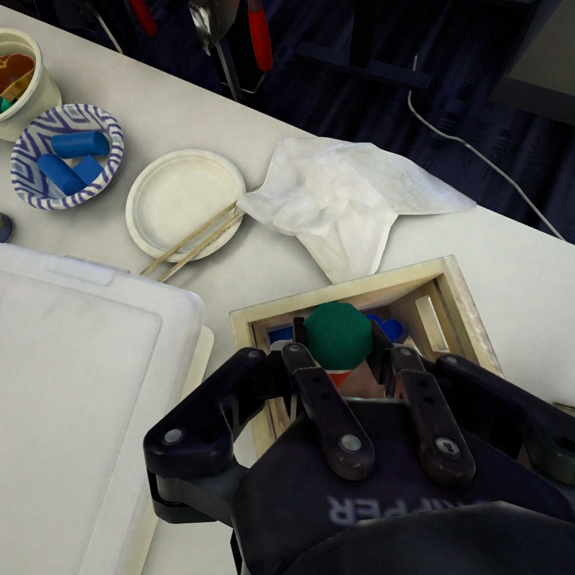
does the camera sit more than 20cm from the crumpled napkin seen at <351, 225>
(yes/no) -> yes
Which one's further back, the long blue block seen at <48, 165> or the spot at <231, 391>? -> Between the spot at <231, 391> and the long blue block seen at <48, 165>, the one that lies farther from the camera is the long blue block seen at <48, 165>.
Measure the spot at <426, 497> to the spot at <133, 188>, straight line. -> Measured in 3D, the distance from the spot at <426, 497> to the spot at <133, 188> is 39.5cm.
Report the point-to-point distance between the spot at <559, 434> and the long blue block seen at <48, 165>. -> The distance of the spot at <559, 434> from the long blue block seen at <48, 165> is about 50.5cm.
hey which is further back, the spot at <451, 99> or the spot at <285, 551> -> Of the spot at <451, 99> and the spot at <285, 551>, the more remote from the camera is the spot at <451, 99>.
